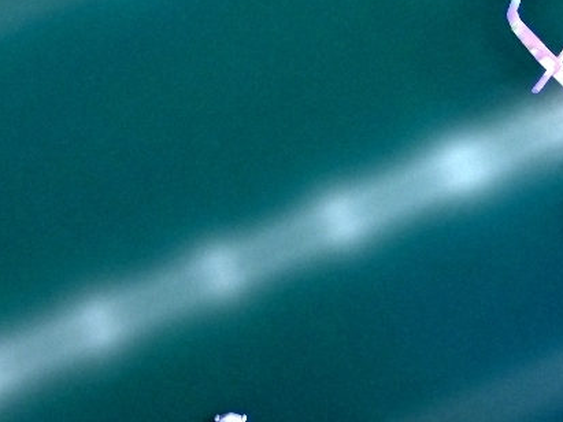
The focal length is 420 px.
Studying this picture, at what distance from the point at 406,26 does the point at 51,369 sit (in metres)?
0.112

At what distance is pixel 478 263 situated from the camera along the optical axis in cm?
10.0

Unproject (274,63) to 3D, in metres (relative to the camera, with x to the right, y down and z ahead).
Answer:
(-0.002, -0.033, 0.098)

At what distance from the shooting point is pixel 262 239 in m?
0.096

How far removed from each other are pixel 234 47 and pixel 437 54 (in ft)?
0.151

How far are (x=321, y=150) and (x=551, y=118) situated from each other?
0.054 meters

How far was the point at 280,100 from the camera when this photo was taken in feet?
0.319

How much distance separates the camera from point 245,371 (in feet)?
0.312

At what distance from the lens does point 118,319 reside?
0.306ft

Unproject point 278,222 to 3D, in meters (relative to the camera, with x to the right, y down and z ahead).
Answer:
(-0.001, 0.003, 0.097)

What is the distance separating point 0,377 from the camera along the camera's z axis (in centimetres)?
9.1

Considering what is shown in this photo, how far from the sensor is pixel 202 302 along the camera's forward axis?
95 mm

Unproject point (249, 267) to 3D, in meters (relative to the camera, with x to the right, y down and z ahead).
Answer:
(-0.007, 0.013, 0.096)

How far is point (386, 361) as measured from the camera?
0.098 metres

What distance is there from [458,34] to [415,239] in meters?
0.047

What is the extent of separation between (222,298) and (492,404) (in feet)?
0.223

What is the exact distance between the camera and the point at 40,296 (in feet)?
0.302

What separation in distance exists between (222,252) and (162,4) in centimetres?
5.7
